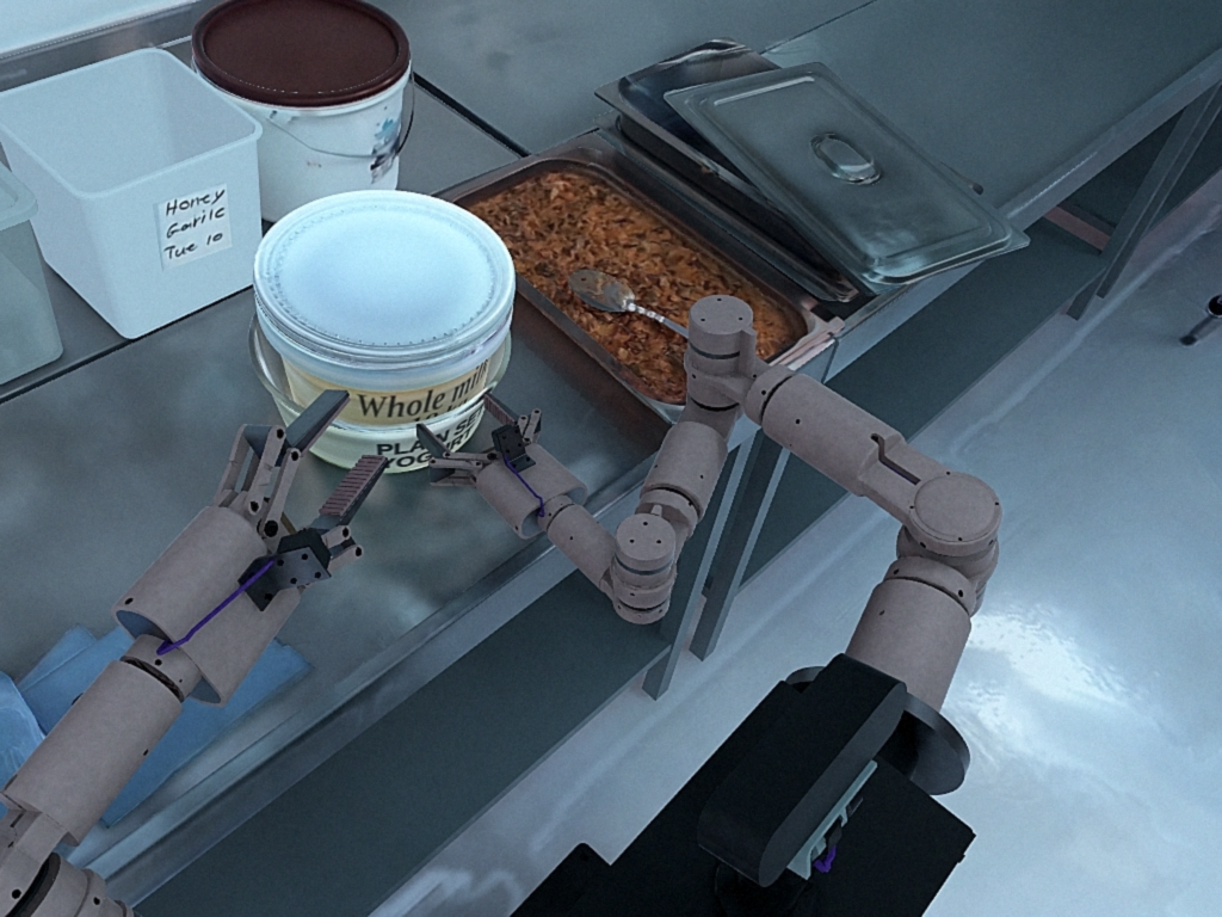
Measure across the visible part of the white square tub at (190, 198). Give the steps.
True size ≈ 32.7 cm
Edge pixels: (103, 60), (196, 310)
Apparent size = √((196 - 103)² + (310 - 60)²) = 267 px
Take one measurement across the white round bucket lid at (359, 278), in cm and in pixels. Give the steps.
True size ≈ 28.2 cm
Edge pixels: (252, 278), (515, 278)
Apparent size = 515 - 252 = 263 px
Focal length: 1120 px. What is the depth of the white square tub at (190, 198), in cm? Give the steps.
Depth = focal length · true size / apparent size = 1120 · 32.7 / 267 = 137.2 cm
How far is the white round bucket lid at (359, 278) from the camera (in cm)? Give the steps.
Depth = focal length · true size / apparent size = 1120 · 28.2 / 263 = 120.1 cm
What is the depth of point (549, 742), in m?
1.899
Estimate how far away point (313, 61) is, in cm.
151.1
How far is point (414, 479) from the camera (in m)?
1.334
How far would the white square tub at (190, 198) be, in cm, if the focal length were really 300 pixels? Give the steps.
Depth = focal length · true size / apparent size = 300 · 32.7 / 267 = 36.7 cm
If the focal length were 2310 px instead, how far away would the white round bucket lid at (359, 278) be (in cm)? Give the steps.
Depth = focal length · true size / apparent size = 2310 · 28.2 / 263 = 247.7 cm
